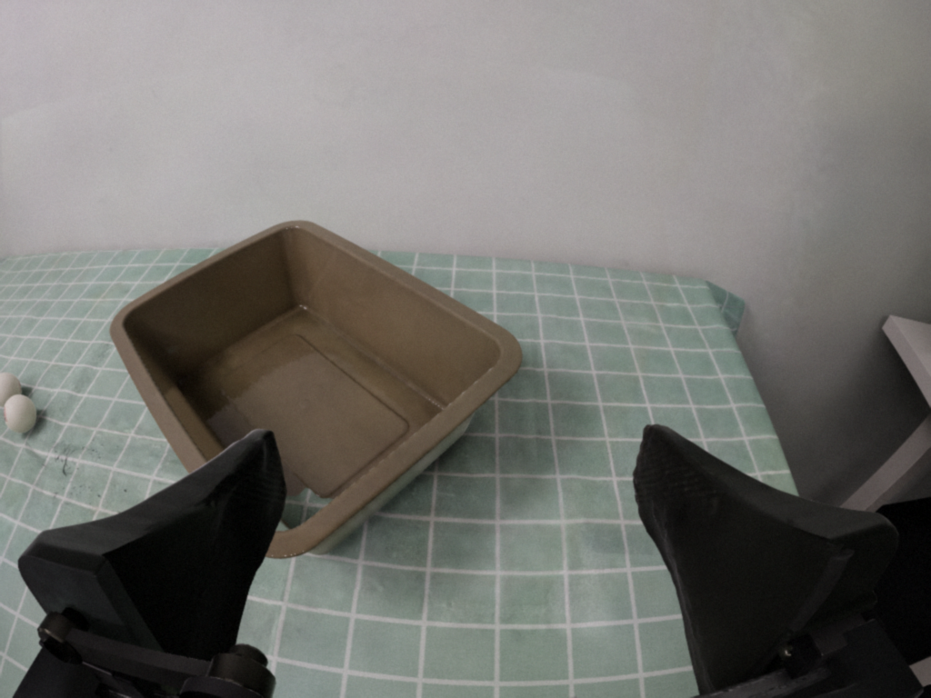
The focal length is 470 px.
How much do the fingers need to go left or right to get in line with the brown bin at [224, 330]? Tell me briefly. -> Should be 9.2 inches to the left.
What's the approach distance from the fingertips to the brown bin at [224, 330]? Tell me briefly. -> Still 12.4 inches.
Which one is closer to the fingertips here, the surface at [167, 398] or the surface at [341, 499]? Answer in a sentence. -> That would be the surface at [341, 499].
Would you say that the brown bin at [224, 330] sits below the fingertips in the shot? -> No.
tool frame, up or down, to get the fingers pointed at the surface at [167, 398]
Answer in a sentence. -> Move the gripper down.
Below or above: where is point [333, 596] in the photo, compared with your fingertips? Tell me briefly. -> Point [333, 596] appears below the fingertips in the photo.
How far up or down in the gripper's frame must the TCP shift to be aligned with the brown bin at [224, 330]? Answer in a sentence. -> It's 2.7 inches down in the gripper's frame.
